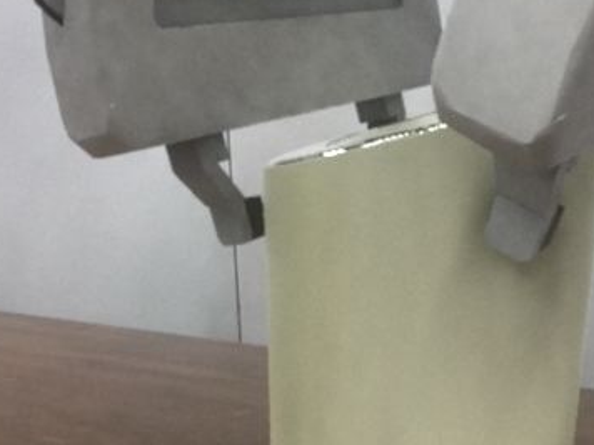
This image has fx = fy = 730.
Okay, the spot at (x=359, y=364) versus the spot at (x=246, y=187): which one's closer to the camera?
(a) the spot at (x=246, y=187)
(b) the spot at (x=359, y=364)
b
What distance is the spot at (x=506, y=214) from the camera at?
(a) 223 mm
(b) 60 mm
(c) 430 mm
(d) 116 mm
a
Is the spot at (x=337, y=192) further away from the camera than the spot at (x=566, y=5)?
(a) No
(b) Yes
b
